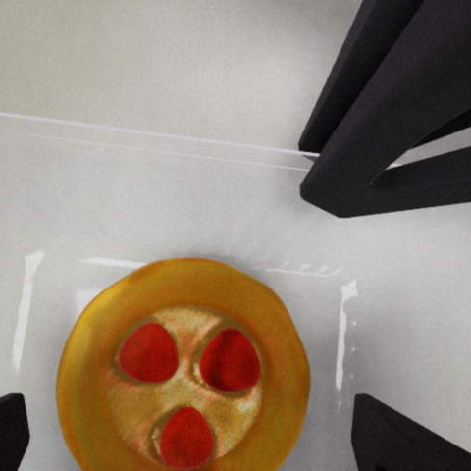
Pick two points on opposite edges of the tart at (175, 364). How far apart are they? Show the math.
Physical size: about 7.1 cm
Opposite edges: (58, 364), (309, 364)
Apparent size = 309 - 58 = 251 px
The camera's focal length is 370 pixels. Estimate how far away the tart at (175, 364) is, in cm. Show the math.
Distance from the camera = focal length * physical size / apparent size = 370 * 7.1 / 251 = 10.5 cm
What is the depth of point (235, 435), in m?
0.106
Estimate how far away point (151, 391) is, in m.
0.105
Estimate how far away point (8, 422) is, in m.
0.083
